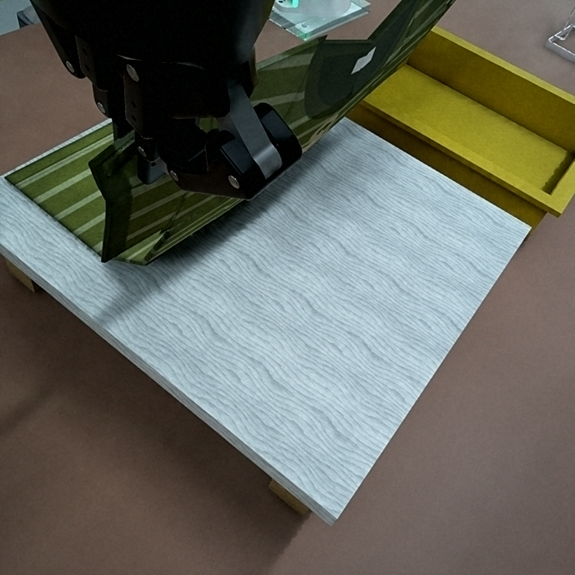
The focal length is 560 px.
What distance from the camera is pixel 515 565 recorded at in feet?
1.64

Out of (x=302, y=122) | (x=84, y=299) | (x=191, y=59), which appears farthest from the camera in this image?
(x=84, y=299)

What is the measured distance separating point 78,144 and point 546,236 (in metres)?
0.61

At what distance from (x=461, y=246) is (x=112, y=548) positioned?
0.43 m

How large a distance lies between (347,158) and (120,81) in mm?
449

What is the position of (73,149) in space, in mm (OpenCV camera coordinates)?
(-216, -139, 565)

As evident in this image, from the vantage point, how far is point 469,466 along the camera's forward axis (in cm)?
54.9

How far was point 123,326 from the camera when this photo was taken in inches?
18.08

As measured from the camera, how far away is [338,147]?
0.65 metres

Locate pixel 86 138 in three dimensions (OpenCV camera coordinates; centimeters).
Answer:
(-20.7, -15.3, 57.8)

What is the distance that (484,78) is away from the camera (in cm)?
91.2

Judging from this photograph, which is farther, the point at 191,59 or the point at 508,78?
the point at 508,78

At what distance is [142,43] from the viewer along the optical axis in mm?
141

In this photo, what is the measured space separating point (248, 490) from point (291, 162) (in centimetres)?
38.1

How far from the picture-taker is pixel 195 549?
0.46 meters

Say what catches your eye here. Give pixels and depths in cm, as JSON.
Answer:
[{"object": "white wire rack", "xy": [548, 44], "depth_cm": 110.9}]

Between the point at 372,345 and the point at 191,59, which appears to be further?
the point at 372,345

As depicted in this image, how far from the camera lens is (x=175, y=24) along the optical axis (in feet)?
0.44
